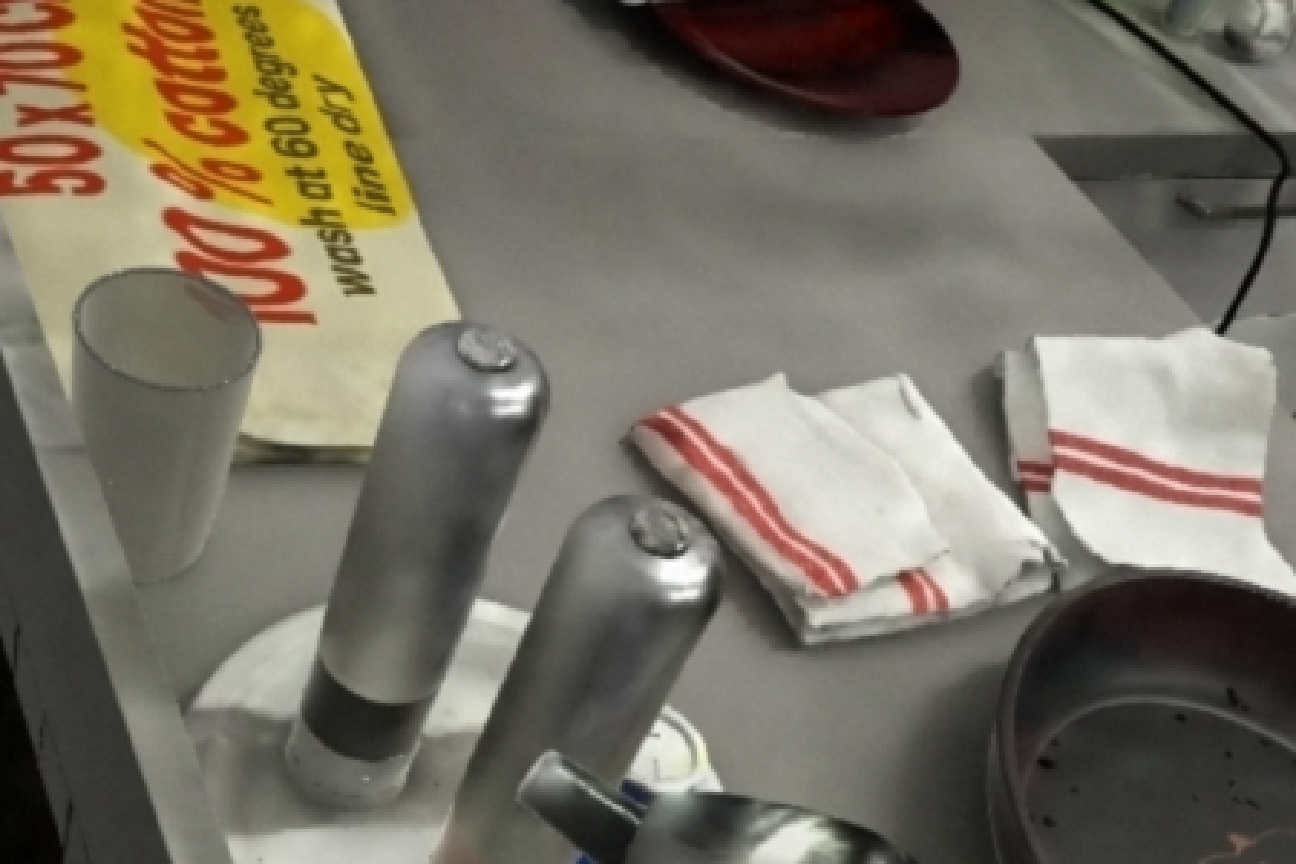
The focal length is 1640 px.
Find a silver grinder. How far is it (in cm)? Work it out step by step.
Pixel: (344, 747)
Edges: (297, 718), (413, 757)
Size in the image = √((413 - 297)² + (757 - 718)²) = 122 px
True size ≈ 4.7 cm
Distance = focal length × true size / size in the image = 1640 × 4.7 / 122 = 63.2 cm
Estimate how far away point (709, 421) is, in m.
0.835
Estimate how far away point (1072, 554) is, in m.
0.878
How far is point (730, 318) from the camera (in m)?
0.943
